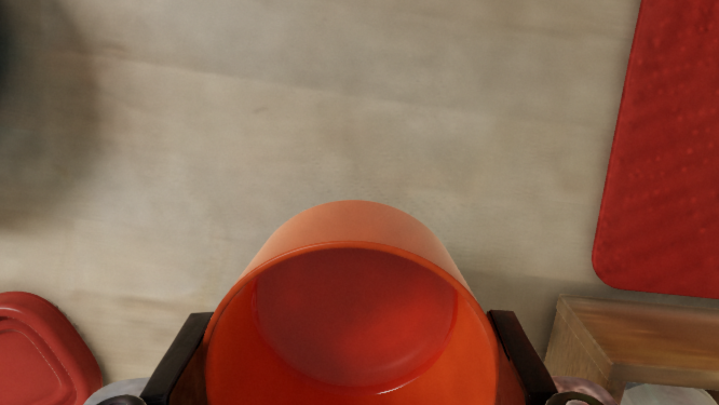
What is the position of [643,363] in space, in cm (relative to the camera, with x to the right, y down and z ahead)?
(9.8, 5.5, 18.5)

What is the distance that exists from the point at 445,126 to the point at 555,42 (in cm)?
5.2

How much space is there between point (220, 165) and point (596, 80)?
0.152m

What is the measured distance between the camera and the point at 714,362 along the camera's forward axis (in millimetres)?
190

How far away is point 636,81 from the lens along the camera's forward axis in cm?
20.2

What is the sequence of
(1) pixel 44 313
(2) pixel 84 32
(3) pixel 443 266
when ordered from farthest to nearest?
1. (1) pixel 44 313
2. (2) pixel 84 32
3. (3) pixel 443 266

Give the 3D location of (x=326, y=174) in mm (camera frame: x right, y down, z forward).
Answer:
(-13, -11, 217)

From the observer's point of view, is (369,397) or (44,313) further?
(44,313)

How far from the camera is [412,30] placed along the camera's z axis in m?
0.200

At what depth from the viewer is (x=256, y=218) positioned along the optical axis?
223 millimetres

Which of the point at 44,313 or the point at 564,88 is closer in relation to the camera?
the point at 564,88

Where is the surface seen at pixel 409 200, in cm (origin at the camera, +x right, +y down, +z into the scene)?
(2.1, -0.1, 22.0)

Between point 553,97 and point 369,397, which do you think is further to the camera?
point 553,97

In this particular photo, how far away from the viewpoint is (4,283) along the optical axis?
0.231 metres

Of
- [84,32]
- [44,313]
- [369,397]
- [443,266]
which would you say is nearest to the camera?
[443,266]

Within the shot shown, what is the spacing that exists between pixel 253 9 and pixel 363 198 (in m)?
0.084

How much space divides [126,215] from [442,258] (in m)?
0.147

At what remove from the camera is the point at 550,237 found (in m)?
0.225

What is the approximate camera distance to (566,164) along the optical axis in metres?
0.216

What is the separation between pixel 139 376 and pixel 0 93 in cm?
13.2

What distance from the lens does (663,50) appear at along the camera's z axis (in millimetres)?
199

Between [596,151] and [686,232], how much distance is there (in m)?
0.052

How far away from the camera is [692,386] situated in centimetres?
18.6
